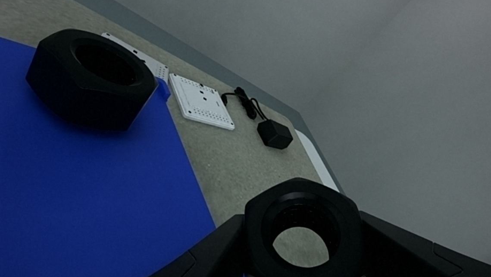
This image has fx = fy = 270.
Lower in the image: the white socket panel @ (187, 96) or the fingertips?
the fingertips
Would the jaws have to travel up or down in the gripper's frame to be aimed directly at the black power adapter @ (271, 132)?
down
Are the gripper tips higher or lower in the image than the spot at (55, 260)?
higher
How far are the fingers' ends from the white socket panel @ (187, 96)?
about 29.5 centimeters
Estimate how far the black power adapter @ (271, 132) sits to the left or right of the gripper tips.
left: 0.3 centimeters
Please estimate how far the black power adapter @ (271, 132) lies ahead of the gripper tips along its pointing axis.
about 32.8 centimeters
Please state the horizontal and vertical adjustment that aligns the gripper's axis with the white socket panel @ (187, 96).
left: 11.7 centimeters, then up: 4.0 centimeters
